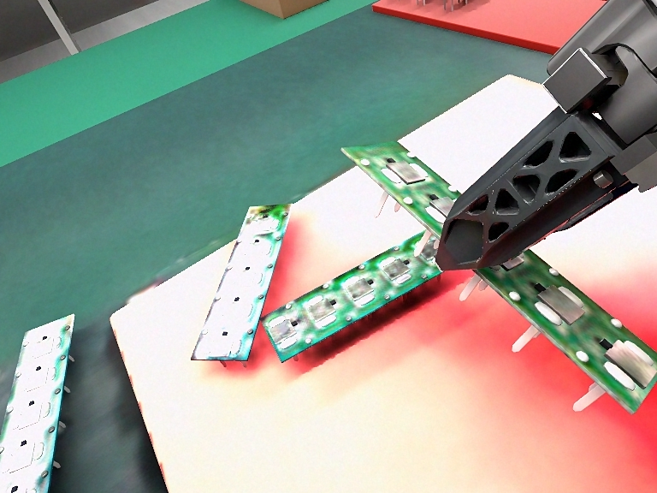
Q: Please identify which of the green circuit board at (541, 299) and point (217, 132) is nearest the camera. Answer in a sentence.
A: The green circuit board at (541, 299) is the nearer one.
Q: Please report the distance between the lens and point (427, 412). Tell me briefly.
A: 0.267 m or so.
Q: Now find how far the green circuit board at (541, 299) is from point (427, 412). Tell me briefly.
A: Straight line: 0.124 m.
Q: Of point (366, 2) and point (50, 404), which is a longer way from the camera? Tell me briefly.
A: Probably point (366, 2).
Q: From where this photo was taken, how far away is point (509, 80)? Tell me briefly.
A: 0.511 m.
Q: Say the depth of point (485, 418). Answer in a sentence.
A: Point (485, 418) sits about 0.257 m away.
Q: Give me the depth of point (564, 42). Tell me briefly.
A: 0.546 m.
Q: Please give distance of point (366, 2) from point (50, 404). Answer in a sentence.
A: I get 0.810 m.
